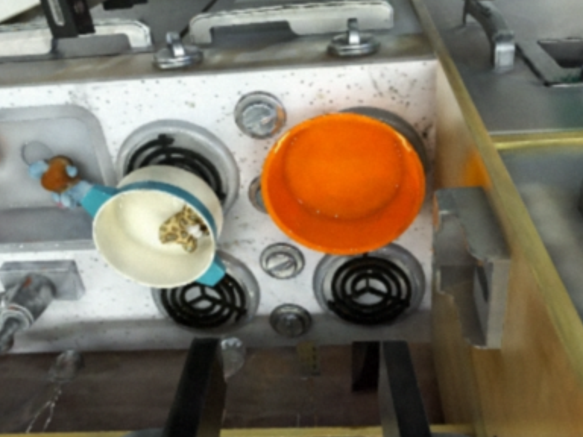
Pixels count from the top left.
[request] Quick check: fingertips to the orange bowl at 343,181, along the approach axis, how far?
[reply] about 41.8 cm
[request] Determine the left-right offset of the orange bowl at 343,181 from the fingertips.
[reply] right by 3.0 cm
[request] How far are the fingers' ends from pixel 542,204?
[reply] about 22.3 cm
